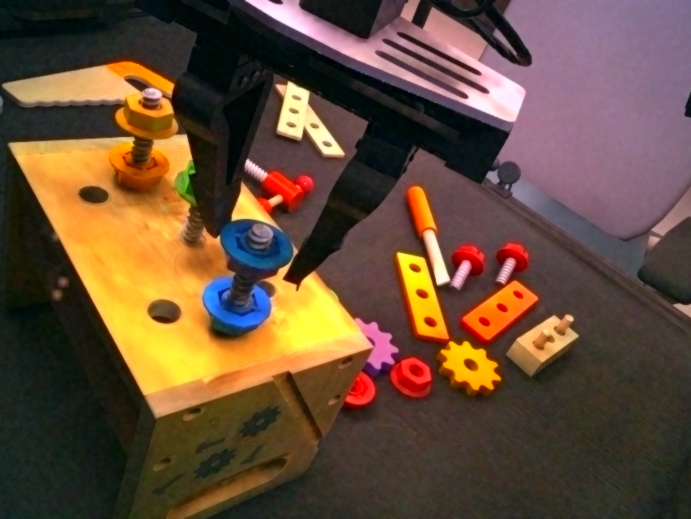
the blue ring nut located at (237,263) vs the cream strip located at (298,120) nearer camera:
blue ring nut
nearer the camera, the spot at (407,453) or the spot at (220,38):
spot at (220,38)
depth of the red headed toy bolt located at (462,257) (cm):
66.5
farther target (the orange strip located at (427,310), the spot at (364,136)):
orange strip located at (427,310)
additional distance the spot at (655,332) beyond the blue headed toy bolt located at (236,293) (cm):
39.2
